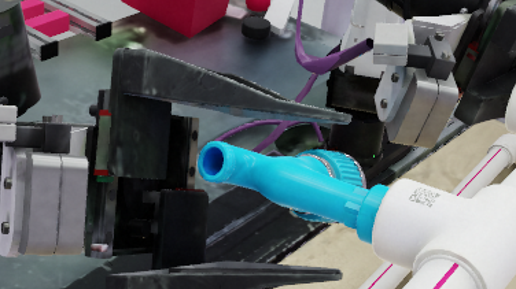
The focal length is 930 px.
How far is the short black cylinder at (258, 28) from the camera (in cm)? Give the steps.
Actual size: about 4.3 cm
Opposite edges: (241, 28), (270, 28)
Size in pixels = 270 - 241 = 29 px
Depth = focal length * actual size / size in pixels = 930 * 4.3 / 29 = 137.9 cm
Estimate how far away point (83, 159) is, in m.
0.388
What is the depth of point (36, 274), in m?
0.926
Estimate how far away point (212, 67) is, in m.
1.347
